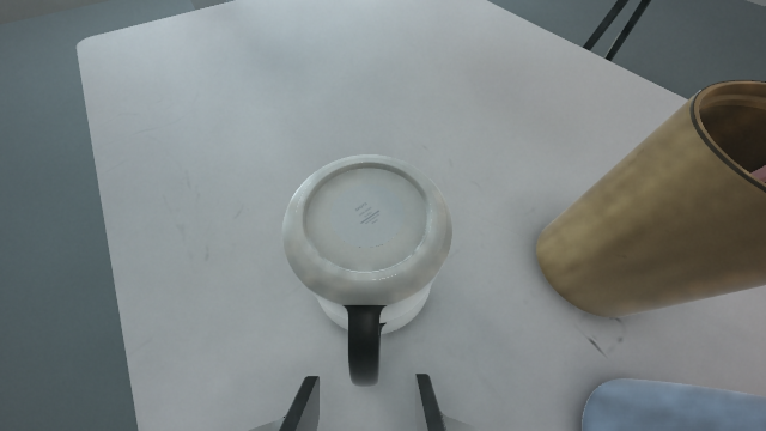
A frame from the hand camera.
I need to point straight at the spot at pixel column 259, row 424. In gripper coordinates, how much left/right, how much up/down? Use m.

Shift 0.068 m to the left and 0.044 m down.

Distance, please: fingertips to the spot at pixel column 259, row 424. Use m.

I estimate 0.089 m.

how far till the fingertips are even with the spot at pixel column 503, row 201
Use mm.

Around 120 mm to go.

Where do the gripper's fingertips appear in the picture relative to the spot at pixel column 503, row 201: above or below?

The gripper's fingertips appear below the spot at pixel column 503, row 201 in the picture.

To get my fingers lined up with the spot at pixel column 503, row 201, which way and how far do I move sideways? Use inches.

Estimate: 4.6 in to the right.

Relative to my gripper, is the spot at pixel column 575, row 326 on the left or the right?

Going by the photo, right.

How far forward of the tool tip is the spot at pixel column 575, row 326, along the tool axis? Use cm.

Around 6.6 cm to go.

